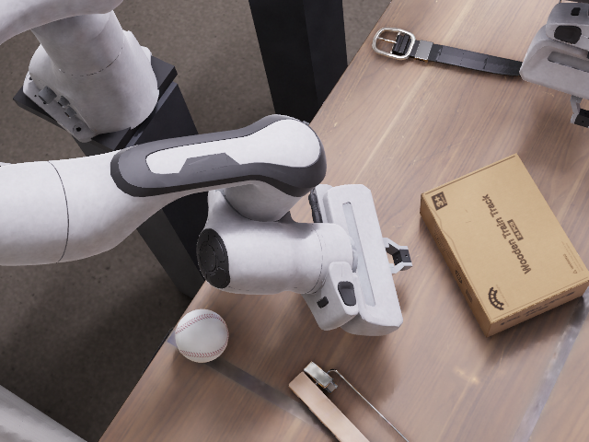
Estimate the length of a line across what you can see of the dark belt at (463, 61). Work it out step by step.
Physical size ≈ 23.1 cm
Opposite edges: (373, 37), (517, 76)
Size in the image = √((517 − 373)² + (76 − 37)²) = 149 px
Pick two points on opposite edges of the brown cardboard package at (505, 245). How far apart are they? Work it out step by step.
Physical size ≈ 21.2 cm
Opposite edges: (467, 174), (541, 313)
Size in the image = √((541 − 467)² + (313 − 174)²) = 157 px
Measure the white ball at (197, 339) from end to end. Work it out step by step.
Physical size ≈ 7.0 cm
Opposite edges: (183, 354), (220, 316)
Size in the image = √((220 − 183)² + (354 − 316)²) = 53 px
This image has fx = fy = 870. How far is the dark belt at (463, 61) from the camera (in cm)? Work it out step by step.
Distance = focal length × physical size / size in the image = 870 × 23.1 / 149 = 134.9 cm
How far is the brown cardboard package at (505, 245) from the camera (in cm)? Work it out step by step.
Distance = focal length × physical size / size in the image = 870 × 21.2 / 157 = 117.5 cm
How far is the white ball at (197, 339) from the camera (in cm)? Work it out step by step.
Distance = focal length × physical size / size in the image = 870 × 7.0 / 53 = 114.9 cm
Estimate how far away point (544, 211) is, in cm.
116.8
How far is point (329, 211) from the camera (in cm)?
111.3
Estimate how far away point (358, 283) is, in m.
1.07
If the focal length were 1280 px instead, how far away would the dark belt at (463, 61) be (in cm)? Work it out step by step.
Distance = focal length × physical size / size in the image = 1280 × 23.1 / 149 = 198.4 cm
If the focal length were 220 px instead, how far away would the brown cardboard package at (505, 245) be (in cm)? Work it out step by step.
Distance = focal length × physical size / size in the image = 220 × 21.2 / 157 = 29.7 cm
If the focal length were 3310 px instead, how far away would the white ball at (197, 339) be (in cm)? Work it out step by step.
Distance = focal length × physical size / size in the image = 3310 × 7.0 / 53 = 437.2 cm
